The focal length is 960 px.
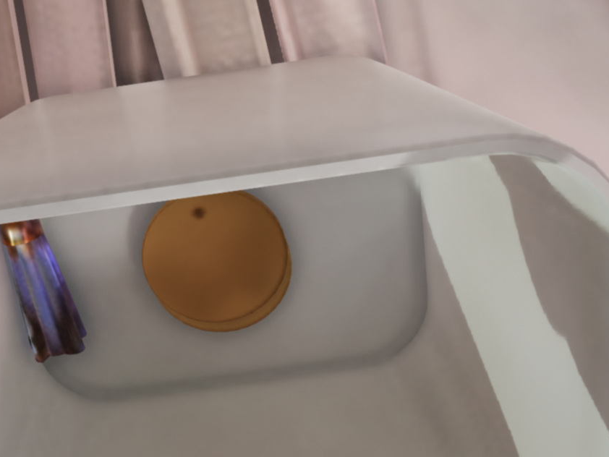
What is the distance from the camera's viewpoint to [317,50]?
172 millimetres

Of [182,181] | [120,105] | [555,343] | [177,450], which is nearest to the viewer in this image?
[182,181]

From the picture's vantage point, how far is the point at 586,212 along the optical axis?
107mm

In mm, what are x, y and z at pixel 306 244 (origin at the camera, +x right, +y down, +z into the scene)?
(0, 3, 181)

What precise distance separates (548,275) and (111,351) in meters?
0.095

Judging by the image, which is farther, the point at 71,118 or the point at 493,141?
the point at 71,118

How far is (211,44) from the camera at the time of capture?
0.167m

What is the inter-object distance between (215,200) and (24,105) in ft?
0.126

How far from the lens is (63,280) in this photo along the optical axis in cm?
17.4

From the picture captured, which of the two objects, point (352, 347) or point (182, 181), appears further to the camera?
point (352, 347)

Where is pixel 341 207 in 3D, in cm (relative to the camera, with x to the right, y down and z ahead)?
(0.7, -0.4, 17.8)

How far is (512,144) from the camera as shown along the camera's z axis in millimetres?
96

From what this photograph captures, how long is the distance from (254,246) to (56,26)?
5.2 centimetres

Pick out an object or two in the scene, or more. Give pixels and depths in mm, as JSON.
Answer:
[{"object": "small tassel", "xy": [41, 273], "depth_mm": 171}]

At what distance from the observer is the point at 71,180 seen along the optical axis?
10.0cm

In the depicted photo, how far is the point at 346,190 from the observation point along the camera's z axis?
177 millimetres

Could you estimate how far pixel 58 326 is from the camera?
0.174m

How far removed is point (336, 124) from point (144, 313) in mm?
86
